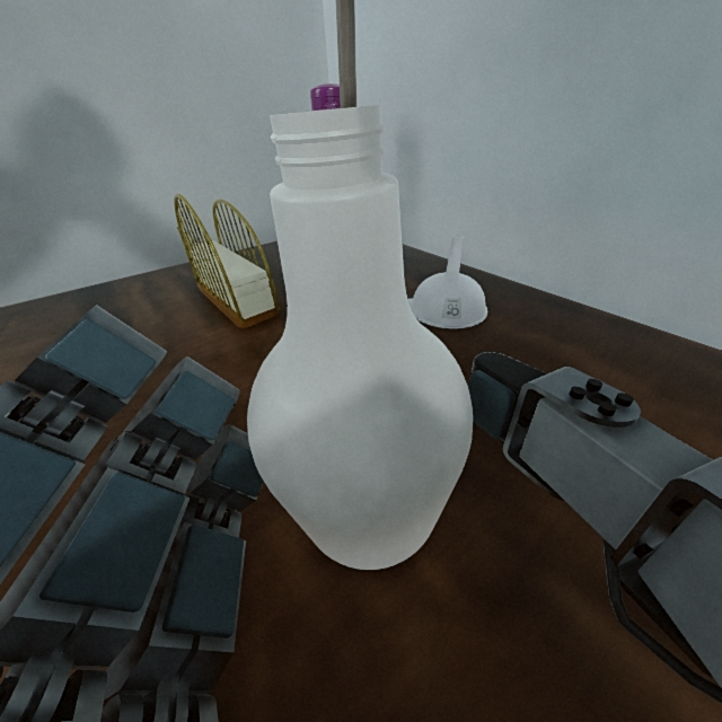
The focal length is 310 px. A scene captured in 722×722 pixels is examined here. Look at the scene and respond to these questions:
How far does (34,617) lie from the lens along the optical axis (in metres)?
0.066

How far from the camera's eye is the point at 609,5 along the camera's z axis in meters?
0.246

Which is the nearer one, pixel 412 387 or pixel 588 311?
pixel 412 387

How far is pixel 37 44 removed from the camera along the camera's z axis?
337 mm

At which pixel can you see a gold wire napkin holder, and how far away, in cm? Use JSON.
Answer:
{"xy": [209, 292], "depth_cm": 37.2}

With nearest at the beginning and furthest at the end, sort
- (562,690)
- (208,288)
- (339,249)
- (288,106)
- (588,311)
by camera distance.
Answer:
(339,249), (562,690), (588,311), (208,288), (288,106)

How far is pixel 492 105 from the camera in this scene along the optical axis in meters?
0.341

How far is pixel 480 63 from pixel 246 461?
456mm

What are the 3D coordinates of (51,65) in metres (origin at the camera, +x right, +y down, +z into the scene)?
(-0.351, -0.334, 0.349)

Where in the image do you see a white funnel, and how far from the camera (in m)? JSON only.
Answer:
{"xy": [431, 306], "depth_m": 0.310}

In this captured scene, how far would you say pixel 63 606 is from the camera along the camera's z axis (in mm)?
70

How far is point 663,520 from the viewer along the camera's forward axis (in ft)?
0.243

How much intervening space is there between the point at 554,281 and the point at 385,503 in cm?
37.5

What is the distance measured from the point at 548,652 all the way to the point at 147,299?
1.573 feet

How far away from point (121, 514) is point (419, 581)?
12.4 centimetres

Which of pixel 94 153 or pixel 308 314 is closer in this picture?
pixel 308 314

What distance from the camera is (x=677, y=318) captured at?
0.946ft

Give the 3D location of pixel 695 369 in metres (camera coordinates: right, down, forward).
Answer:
(0.269, 0.007, 0.247)

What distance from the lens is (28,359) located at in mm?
297
